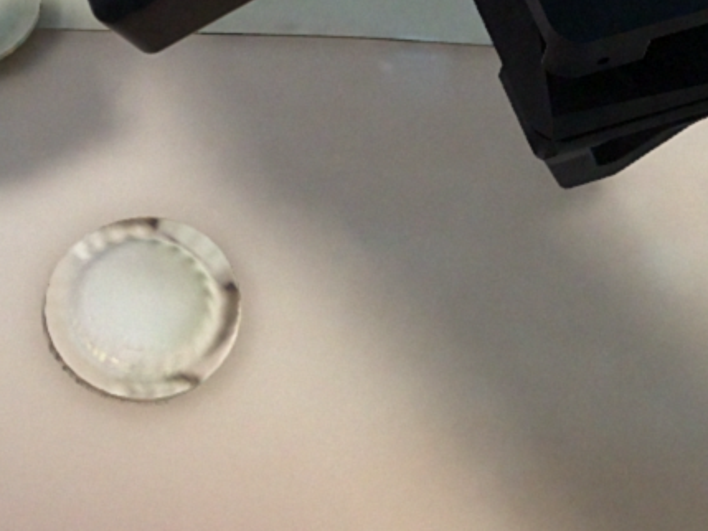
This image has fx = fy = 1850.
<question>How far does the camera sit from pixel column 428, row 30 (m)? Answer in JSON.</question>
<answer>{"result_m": 0.507}</answer>
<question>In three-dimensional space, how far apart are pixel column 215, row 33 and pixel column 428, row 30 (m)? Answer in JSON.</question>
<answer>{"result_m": 0.058}</answer>
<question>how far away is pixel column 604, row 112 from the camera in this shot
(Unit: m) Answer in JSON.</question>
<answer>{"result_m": 0.350}</answer>
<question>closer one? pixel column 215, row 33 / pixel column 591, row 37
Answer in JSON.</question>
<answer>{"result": "pixel column 591, row 37"}</answer>
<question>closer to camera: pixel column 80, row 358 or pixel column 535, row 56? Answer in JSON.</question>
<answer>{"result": "pixel column 535, row 56"}</answer>
